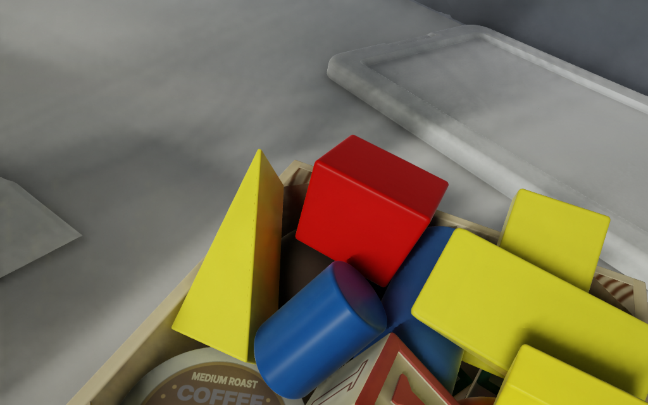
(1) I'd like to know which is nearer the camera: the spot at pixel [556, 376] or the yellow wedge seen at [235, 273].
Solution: spot at pixel [556, 376]
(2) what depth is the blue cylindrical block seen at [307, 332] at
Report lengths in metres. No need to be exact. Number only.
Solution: 0.12
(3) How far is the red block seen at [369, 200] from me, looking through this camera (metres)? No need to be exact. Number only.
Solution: 0.15
